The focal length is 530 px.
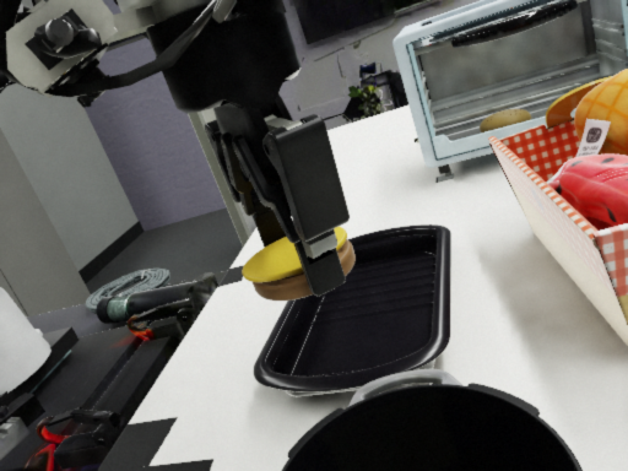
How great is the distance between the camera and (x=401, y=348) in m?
0.413

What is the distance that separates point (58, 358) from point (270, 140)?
1.707 ft

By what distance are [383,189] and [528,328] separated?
0.442 metres

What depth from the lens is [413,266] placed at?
534 millimetres

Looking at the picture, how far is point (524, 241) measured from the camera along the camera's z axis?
0.513 meters

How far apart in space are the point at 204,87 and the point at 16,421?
438mm

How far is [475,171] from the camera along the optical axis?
0.745m

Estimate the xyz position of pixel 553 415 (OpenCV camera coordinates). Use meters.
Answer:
(0.140, 0.105, 0.309)

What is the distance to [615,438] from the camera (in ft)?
0.924

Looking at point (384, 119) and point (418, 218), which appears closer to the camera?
point (418, 218)

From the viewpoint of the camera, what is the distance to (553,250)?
0.449 metres

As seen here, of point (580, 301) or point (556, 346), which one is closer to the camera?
point (556, 346)

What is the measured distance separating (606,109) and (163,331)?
1.737 ft

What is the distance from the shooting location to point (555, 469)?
19.8 cm

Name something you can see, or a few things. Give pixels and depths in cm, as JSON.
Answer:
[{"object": "burger patty", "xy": [290, 286], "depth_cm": 31.4}]

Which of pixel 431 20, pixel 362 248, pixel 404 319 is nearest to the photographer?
pixel 404 319

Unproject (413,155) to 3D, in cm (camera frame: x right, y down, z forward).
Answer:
(17.5, -14.1, 92.8)

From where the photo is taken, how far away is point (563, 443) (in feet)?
0.609
